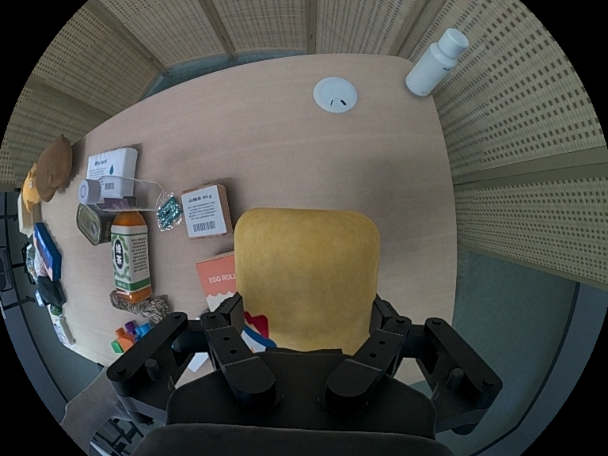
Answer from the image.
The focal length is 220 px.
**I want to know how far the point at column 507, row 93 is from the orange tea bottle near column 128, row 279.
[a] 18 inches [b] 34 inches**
b

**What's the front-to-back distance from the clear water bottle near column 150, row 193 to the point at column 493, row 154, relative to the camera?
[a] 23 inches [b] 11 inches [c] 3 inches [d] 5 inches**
d

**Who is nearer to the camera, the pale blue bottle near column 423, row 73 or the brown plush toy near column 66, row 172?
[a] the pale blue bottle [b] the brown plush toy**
a

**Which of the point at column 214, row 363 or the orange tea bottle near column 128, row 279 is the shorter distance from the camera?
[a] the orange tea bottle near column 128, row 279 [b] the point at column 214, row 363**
b

